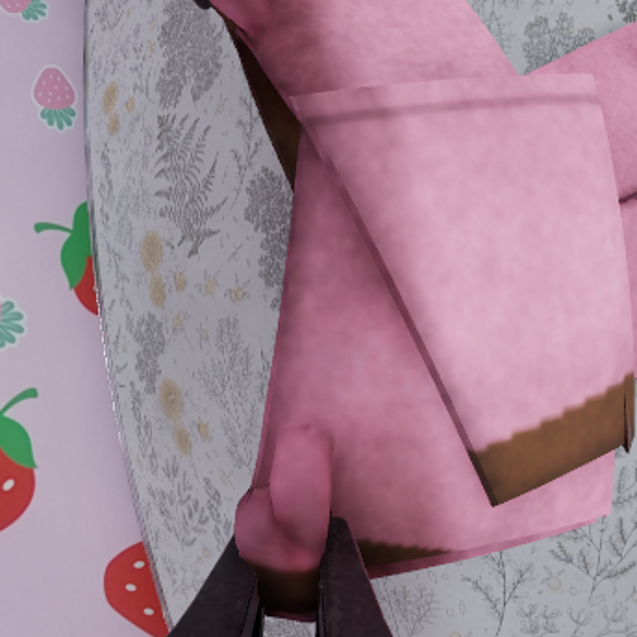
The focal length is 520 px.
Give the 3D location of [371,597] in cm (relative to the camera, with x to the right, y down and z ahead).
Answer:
(0.8, 4.2, 6.9)

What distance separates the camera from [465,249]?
0.086m

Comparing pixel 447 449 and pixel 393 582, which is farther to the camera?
pixel 393 582

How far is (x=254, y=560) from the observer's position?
7.5cm

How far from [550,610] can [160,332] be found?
16.18 inches

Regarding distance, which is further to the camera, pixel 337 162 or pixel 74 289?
pixel 74 289

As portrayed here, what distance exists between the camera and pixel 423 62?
125 millimetres

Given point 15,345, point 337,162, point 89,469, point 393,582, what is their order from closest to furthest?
point 337,162 → point 393,582 → point 15,345 → point 89,469

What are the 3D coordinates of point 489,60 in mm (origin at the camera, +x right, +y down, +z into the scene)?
(48, -71, 124)

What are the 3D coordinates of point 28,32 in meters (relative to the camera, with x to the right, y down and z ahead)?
(-0.399, -0.383, 0.548)

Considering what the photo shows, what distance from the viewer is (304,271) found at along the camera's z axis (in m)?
0.091

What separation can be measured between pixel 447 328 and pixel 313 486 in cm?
3.5

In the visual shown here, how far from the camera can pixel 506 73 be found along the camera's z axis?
4.89 inches

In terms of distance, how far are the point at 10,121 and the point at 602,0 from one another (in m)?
0.631

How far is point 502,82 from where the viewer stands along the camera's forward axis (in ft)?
0.276

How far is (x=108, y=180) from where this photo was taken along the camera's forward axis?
0.539 metres

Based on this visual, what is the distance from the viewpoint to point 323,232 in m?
0.090

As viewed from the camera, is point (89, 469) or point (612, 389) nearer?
point (612, 389)

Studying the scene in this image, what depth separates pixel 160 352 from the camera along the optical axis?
491 mm

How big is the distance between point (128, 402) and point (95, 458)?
9.9 cm

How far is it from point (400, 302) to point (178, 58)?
18.43 inches

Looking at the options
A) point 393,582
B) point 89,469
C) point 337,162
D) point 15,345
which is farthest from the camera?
point 89,469
